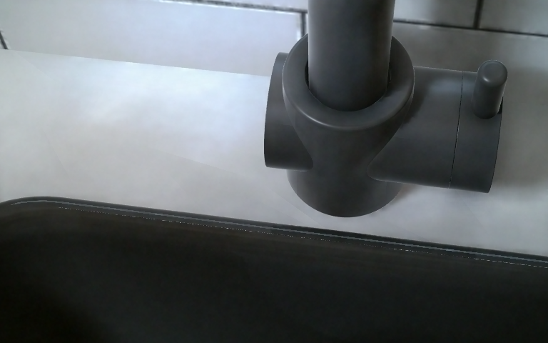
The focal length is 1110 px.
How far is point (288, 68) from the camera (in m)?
0.290
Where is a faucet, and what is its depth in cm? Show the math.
Location: (423, 144)
Endpoints: (265, 116), (456, 135)
Size in pixels = √((456 - 265)² + (135 - 116)²) = 192 px
Physical size ≈ 5.0 cm
Distance = focal length · physical size / size in pixels = 1110 · 5.0 / 192 = 28.9 cm
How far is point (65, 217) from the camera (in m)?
0.321
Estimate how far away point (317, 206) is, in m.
0.320
